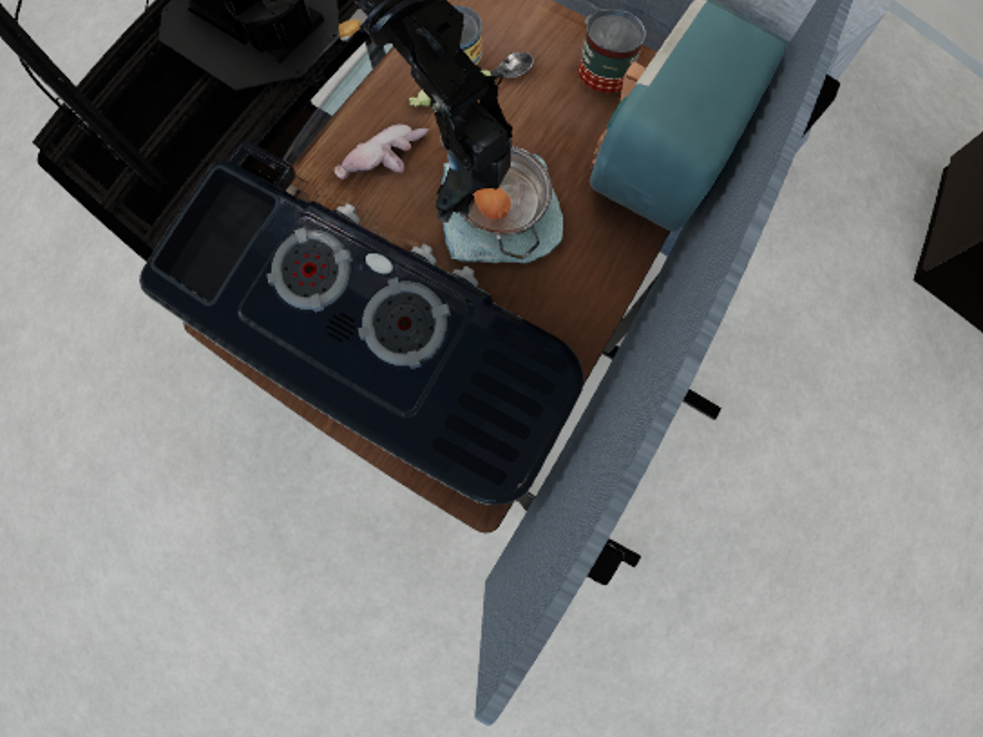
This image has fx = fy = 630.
### Determine the distance from the tomato sauce can near (607, 64) to the pink plush toy near (368, 160). (Unit: centimetres)
28.1 cm

### Where along the depth axis is the pink plush toy near (368, 160), counting from the camera? (Unit: centimetres)
65.1 cm

### Not the length, the width: how wide is the dark blue toy stove near (415, 397)? (Unit: centimetres)
17.7 cm

